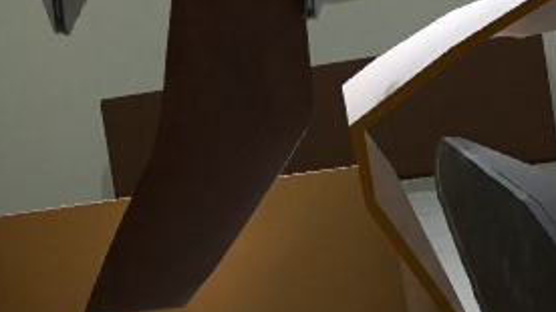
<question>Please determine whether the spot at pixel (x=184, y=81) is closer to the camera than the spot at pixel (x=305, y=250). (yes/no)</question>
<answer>yes</answer>
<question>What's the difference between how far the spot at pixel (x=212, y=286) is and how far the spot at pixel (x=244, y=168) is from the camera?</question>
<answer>Estimated 91.1 cm.</answer>
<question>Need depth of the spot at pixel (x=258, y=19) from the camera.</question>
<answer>The camera is 13.3 cm from the spot at pixel (x=258, y=19).</answer>
